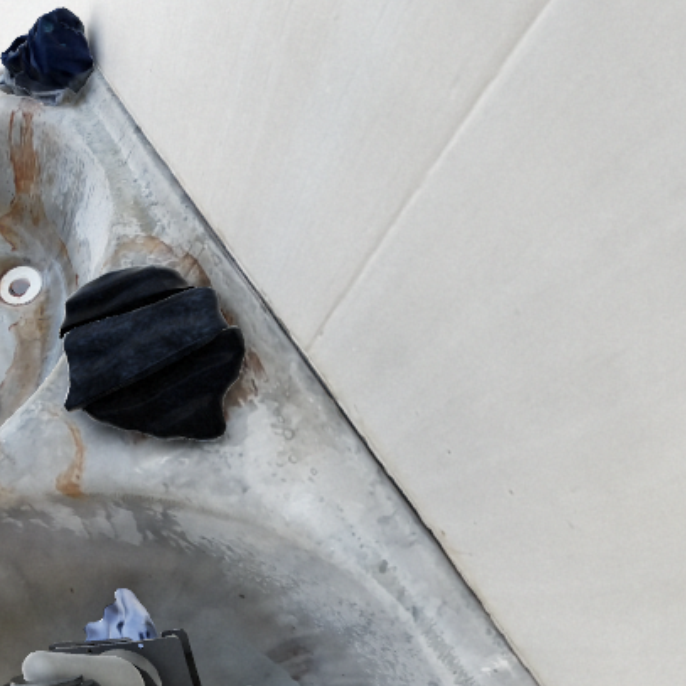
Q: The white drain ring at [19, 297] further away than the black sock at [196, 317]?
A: Yes
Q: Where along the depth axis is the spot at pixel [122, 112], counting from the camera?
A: 369 mm
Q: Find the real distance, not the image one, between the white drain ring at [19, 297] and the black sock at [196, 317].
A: 328 mm
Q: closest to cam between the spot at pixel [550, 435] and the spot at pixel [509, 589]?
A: The spot at pixel [550, 435]
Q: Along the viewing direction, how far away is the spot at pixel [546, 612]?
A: 203 mm
